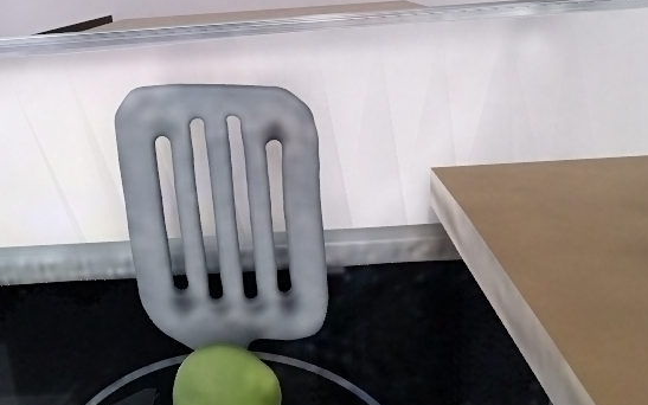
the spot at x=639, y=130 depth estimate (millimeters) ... 175
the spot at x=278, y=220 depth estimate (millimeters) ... 177
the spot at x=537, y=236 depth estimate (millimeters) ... 128
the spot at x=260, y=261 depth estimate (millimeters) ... 126
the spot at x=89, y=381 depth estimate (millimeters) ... 184
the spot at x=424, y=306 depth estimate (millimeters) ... 181
